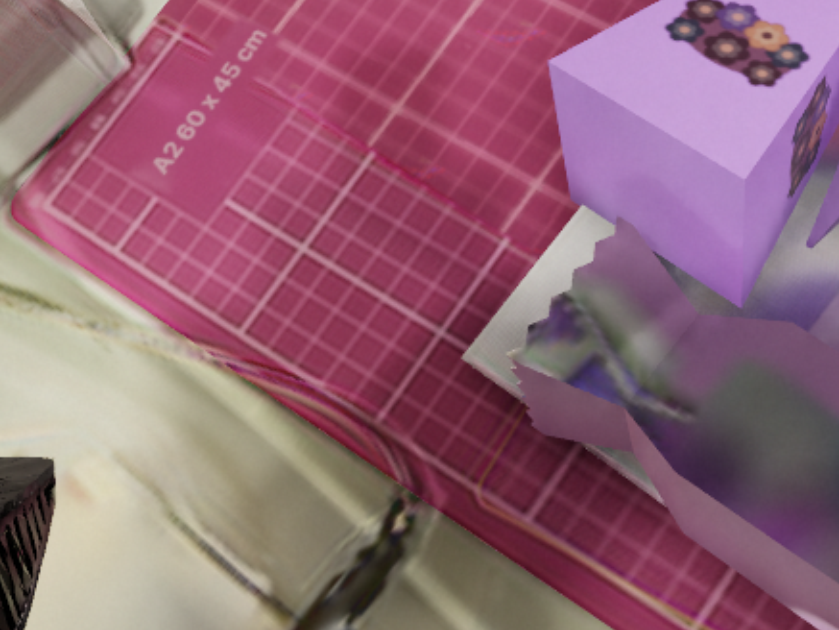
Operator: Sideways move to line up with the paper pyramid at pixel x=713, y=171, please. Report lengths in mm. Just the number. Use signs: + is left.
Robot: -93
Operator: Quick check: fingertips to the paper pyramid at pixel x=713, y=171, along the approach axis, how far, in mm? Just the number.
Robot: 137
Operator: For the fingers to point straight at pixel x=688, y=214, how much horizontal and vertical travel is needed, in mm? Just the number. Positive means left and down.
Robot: (-87, 5)
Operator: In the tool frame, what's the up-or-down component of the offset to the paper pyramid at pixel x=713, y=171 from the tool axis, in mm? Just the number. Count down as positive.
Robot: -5
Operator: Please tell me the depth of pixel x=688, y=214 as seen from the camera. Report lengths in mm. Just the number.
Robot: 343
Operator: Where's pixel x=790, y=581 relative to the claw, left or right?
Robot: right
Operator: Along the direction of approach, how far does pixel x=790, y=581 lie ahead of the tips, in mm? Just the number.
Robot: 120
